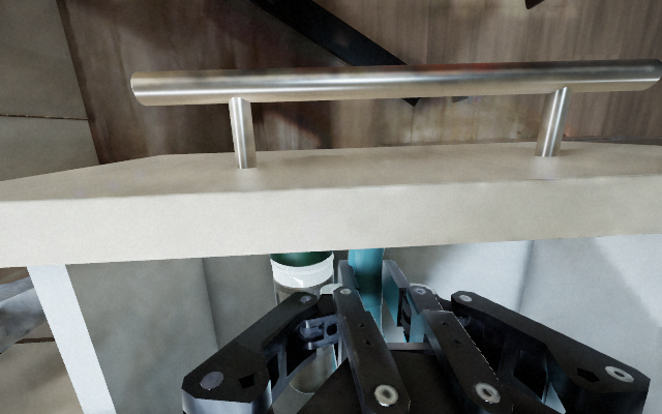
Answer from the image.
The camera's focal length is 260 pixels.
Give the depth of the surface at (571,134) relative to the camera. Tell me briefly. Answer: 0.879 m from the camera.
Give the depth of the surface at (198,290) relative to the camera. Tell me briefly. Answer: 0.178 m from the camera.
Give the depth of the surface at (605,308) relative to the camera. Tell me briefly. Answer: 0.148 m from the camera.
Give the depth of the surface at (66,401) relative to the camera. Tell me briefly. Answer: 0.183 m from the camera.
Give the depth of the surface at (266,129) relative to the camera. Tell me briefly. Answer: 0.833 m from the camera.
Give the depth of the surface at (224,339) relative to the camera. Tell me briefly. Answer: 0.205 m from the camera.
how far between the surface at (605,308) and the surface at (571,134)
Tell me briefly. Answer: About 1.020 m apart.
